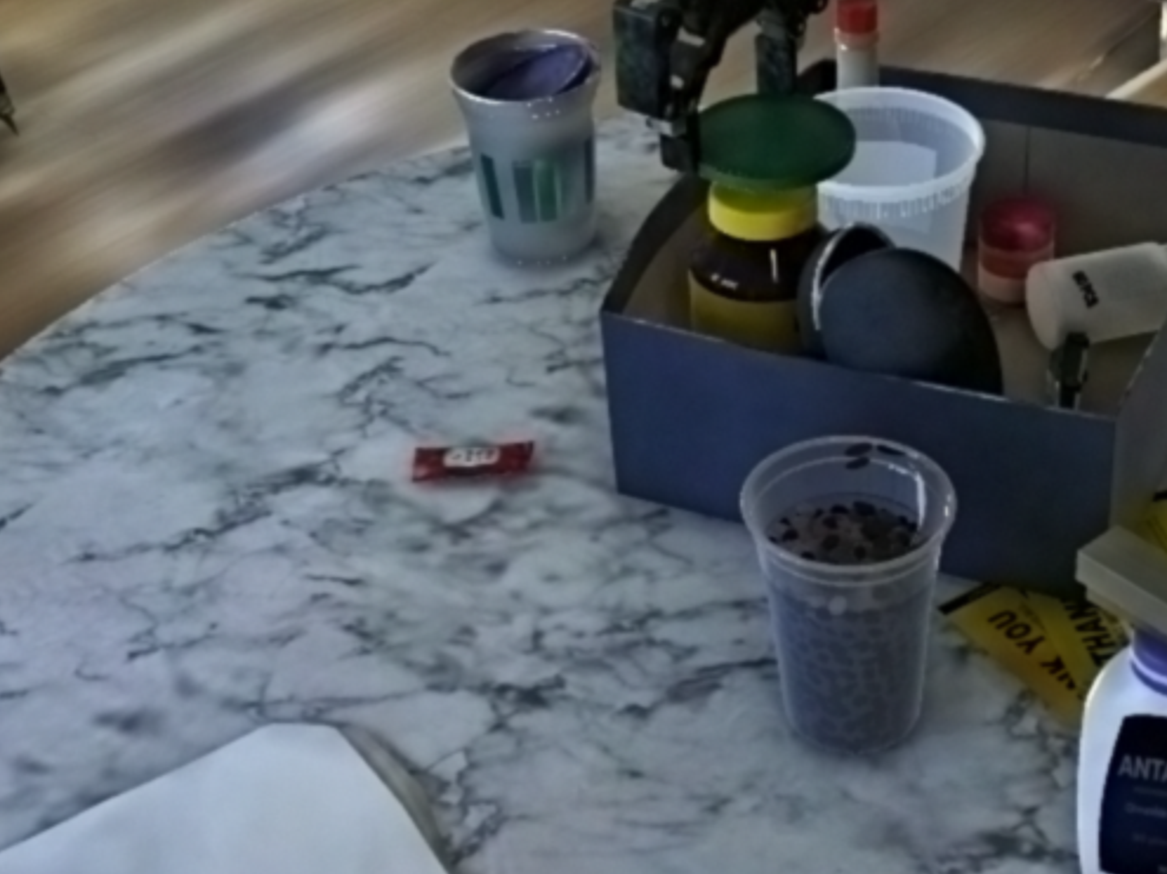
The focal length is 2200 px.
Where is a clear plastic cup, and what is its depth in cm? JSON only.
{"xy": [866, 689], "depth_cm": 97.2}
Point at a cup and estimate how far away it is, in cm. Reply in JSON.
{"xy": [548, 180], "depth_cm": 133.5}
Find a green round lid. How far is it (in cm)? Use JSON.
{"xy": [753, 128], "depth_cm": 112.5}
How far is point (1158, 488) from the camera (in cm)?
115.6
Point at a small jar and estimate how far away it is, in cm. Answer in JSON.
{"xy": [1010, 222], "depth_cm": 128.4}
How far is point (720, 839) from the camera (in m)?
0.957
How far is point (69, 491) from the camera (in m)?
1.191
